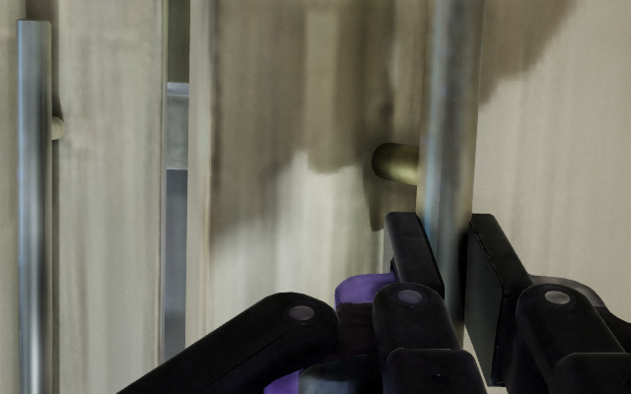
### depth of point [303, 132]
Point [303, 132] sits about 6.9 in away.

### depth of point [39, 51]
Point [39, 51] sits about 10.4 in away.

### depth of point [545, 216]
Point [545, 216] sits about 8.2 in away.

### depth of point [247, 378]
Point [247, 378] sits about 4.1 in away.

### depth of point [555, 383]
Point [555, 383] sits about 4.2 in away.

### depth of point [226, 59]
Point [226, 59] sits about 6.5 in away.

